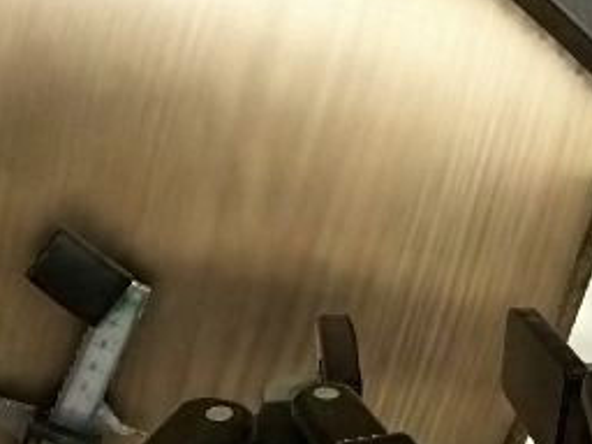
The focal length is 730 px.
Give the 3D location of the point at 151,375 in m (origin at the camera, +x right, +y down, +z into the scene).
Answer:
(-0.057, 0.060, 0.277)

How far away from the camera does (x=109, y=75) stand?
25.0cm

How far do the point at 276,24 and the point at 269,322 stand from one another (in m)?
0.113

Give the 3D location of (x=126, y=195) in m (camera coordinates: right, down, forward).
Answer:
(-0.062, -0.010, 0.261)

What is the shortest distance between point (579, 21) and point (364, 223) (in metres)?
0.113

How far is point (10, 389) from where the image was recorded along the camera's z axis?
10.53 inches

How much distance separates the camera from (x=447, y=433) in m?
0.308

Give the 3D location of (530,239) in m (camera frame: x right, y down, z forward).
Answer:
(0.098, 0.006, 0.295)

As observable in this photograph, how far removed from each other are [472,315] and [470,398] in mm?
39

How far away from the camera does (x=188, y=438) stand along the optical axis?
0.355 ft

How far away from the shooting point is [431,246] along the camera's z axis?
28.7 centimetres

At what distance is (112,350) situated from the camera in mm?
264

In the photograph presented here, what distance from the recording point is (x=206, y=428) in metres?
0.111

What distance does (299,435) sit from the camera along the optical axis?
11.9 centimetres

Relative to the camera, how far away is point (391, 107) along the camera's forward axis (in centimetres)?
27.2
